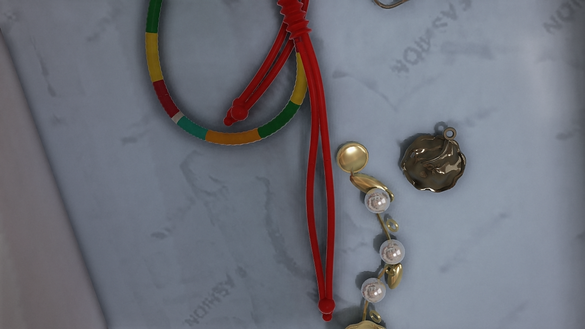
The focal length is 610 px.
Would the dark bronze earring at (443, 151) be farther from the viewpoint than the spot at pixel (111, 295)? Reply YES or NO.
NO
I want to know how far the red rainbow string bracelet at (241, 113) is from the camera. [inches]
Roughly 5.9 inches from the viewpoint.
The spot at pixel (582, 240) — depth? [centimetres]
Roughly 15.3 centimetres from the viewpoint.
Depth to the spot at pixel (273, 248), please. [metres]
It's 0.163 metres away.
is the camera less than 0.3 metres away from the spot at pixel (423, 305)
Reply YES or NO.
YES
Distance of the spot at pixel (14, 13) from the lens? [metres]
Roughly 0.154 metres.
